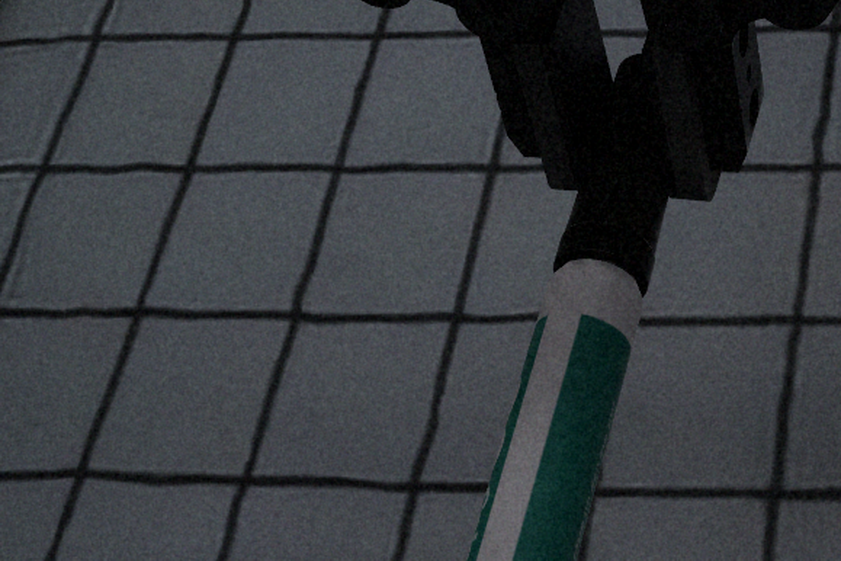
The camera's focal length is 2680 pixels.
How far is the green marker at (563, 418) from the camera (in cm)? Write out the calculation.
Actual size ≈ 1.6 cm
Edges: (512, 403), (609, 431)
Size in pixels = √((609 - 512)² + (431 - 403)²) = 101 px
Depth = focal length × actual size / size in pixels = 2680 × 1.6 / 101 = 42.5 cm
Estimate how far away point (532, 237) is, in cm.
61.6
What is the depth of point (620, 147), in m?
0.448
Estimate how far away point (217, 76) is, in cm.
67.7
